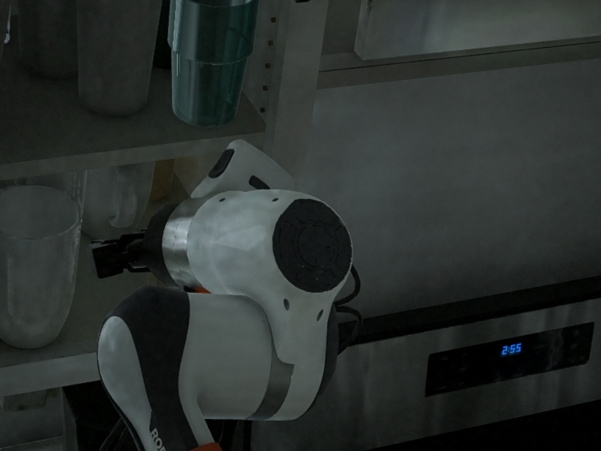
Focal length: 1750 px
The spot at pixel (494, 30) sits 5.6 feet from the camera.
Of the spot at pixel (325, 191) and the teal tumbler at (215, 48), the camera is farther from the spot at pixel (325, 191).
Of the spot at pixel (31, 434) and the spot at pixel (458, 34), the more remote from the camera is the spot at pixel (31, 434).
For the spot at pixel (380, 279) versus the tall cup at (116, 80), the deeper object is the spot at pixel (380, 279).
